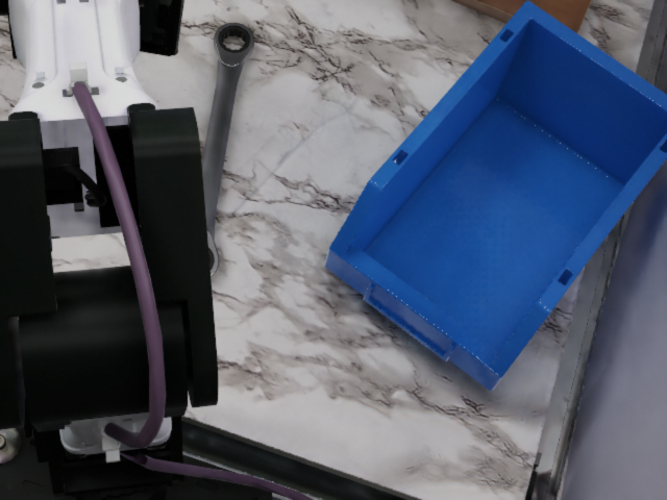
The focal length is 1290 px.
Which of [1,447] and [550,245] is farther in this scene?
[550,245]

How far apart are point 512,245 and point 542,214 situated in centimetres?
3.9

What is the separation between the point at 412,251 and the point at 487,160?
10.5cm

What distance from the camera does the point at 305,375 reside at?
0.952 meters

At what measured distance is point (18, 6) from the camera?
2.079 feet

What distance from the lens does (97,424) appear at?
1.943 ft

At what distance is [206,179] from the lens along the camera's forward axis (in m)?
0.998

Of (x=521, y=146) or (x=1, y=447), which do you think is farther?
(x=521, y=146)

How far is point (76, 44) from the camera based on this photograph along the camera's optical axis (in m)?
0.571

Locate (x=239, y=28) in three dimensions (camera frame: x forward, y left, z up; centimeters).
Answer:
(105.6, 7.7, 18.1)

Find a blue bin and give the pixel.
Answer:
[408,243]

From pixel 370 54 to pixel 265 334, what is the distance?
0.266 metres

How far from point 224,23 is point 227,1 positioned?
2.2 cm

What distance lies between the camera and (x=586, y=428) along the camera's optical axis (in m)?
0.968

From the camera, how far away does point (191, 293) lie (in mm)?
510

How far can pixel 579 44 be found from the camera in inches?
37.96

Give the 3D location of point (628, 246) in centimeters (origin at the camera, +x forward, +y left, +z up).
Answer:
(103.7, -23.7, 0.3)

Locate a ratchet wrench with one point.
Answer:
(220, 130)

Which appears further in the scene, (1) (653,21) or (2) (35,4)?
(1) (653,21)
